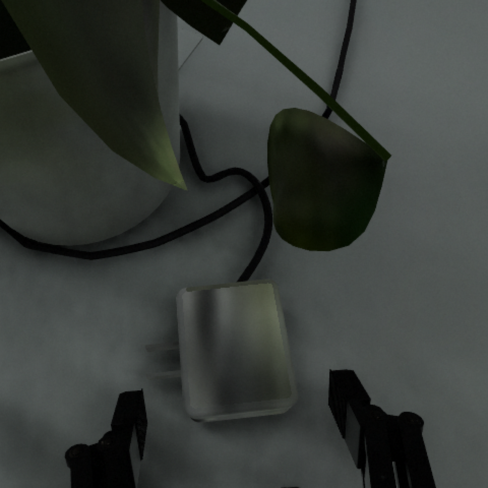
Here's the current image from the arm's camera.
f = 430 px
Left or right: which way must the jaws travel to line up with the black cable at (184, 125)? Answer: Left, no doubt.
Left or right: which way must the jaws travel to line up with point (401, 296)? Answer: Right, no doubt.
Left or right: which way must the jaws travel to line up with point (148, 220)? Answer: Left, no doubt.
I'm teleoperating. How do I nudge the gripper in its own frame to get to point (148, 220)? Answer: You'd move 4.2 cm to the left, 4.1 cm up and 9.5 cm forward.
